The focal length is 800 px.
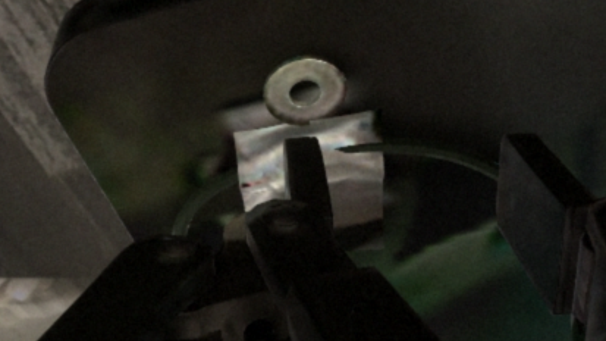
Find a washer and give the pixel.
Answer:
[330,94]

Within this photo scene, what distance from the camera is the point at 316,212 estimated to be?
0.395 ft

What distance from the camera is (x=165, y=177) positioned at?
0.733 ft

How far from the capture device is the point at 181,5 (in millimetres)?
186

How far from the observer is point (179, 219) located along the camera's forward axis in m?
0.23

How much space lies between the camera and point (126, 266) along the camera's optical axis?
0.12 meters

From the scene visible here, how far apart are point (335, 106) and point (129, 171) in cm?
6.1

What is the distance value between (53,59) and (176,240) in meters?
0.09

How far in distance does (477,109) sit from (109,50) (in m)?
0.10

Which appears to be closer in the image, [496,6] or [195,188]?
[496,6]

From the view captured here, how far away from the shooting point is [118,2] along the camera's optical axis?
0.638 feet

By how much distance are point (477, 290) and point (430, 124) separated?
0.08 m

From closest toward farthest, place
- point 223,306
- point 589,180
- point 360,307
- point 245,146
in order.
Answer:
point 360,307, point 223,306, point 245,146, point 589,180

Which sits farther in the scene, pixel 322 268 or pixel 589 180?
pixel 589 180

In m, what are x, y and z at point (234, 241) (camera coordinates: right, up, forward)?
(-0.012, -0.012, 0.133)

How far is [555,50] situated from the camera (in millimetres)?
201

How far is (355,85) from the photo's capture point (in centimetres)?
20.5

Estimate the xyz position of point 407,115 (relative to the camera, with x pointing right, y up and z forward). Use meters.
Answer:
(0.028, 0.015, 0.213)
